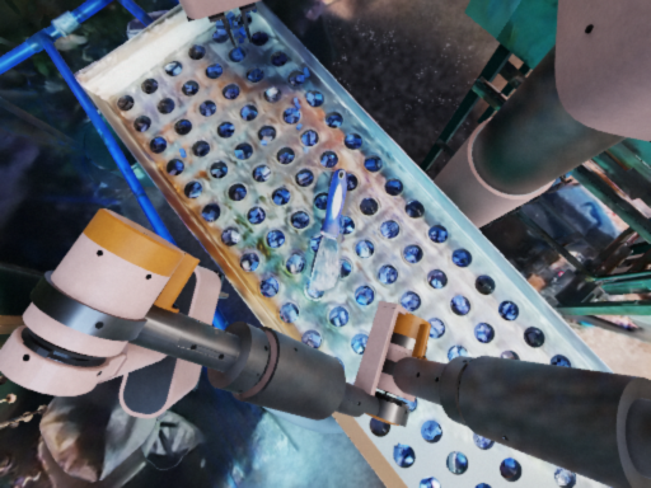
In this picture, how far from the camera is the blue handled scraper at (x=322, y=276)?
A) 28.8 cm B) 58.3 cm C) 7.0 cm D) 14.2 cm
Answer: B
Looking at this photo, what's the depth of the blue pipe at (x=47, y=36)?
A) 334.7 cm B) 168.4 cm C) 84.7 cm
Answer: C
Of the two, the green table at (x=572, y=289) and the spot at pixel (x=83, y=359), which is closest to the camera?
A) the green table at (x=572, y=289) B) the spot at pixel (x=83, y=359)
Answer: B
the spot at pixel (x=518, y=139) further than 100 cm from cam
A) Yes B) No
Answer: B
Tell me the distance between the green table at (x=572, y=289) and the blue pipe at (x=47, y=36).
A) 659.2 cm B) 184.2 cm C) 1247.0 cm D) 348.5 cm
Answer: B
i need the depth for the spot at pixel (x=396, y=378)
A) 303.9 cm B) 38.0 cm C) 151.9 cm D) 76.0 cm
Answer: B
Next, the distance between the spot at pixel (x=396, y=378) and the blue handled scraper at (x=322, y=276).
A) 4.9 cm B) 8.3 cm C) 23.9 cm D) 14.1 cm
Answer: C
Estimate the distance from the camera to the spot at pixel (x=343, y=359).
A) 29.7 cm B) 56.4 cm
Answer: B
